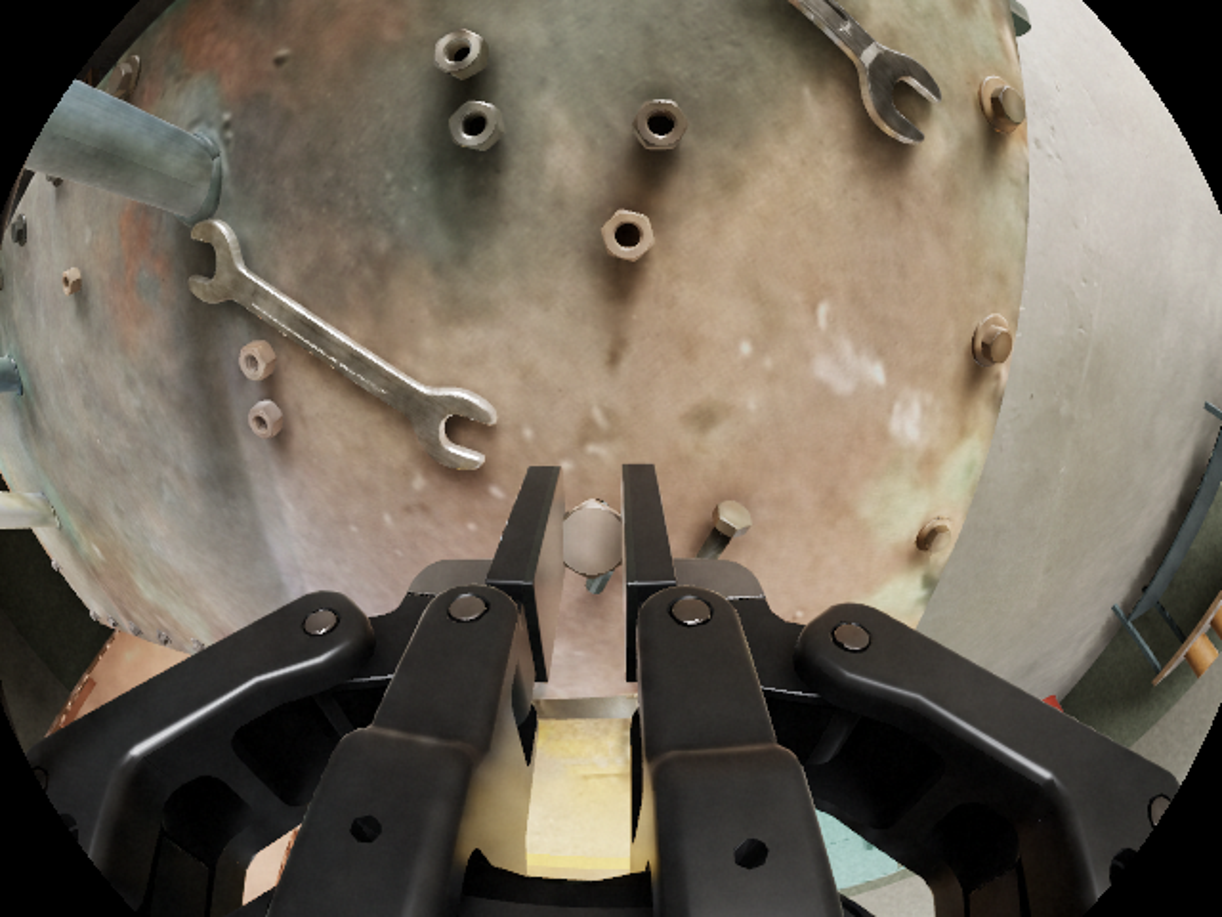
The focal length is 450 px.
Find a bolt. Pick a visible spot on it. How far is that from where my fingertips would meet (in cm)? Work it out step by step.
Where the fingertips would meet: pixel (592, 513), depth ≈ 9.5 cm
Bolt: pixel (596, 532), depth ≈ 9.0 cm
Forward = object depth − fingertip depth = 9.0 − 9.5 = -0.5 cm
Right of the fingertips ≈ 0.1 cm
Down from the fingertips ≈ 0.3 cm
Distance = √(forward² + right² + down²) = √((-0.5)² + 0.1² + 0.3²) = 0.6 cm
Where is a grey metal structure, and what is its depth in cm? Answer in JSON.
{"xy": [189, 167], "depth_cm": 8.8}
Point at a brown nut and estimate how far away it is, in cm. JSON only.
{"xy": [619, 251], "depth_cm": 12.4}
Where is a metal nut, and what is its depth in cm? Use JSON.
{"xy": [463, 119], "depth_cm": 10.1}
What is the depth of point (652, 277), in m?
0.137
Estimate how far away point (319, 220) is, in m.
0.121
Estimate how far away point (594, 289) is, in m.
0.139
